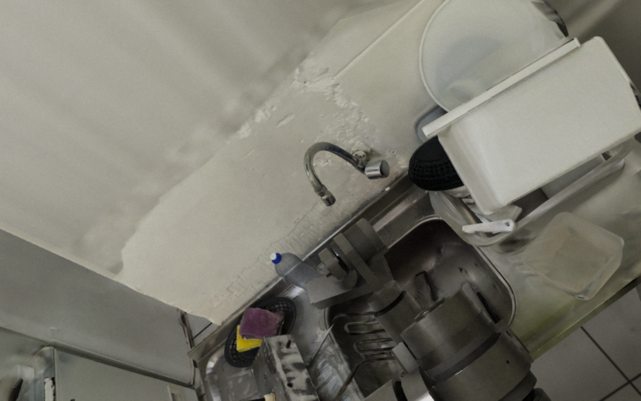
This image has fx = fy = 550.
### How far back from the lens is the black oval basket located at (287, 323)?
142 cm

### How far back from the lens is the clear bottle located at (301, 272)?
129 cm

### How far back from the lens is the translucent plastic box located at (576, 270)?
108 cm

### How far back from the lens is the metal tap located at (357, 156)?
127 cm

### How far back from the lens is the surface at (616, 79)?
90 cm

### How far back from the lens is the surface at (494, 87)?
94 cm

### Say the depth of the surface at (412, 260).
142 cm

